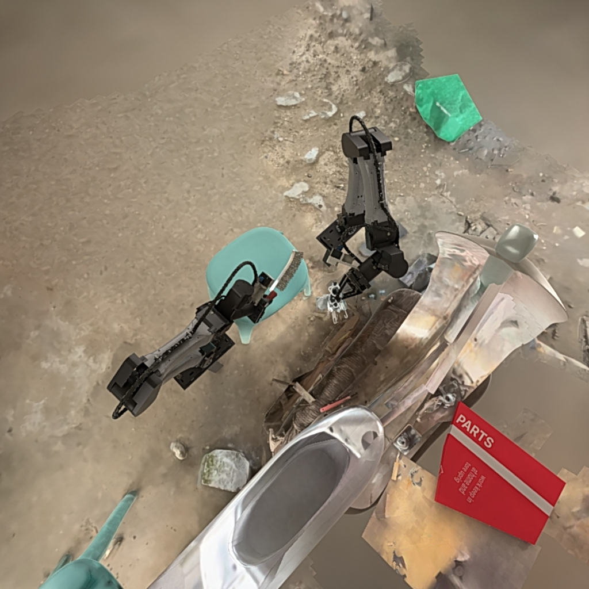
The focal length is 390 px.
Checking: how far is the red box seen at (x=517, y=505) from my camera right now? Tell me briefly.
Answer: I'd say 110.1cm.
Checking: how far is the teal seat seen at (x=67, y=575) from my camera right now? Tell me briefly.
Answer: I'd say 107.3cm.
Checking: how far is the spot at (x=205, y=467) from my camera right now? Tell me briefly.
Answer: I'd say 149.2cm.
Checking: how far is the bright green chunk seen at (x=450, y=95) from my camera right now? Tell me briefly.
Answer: I'd say 188.4cm.
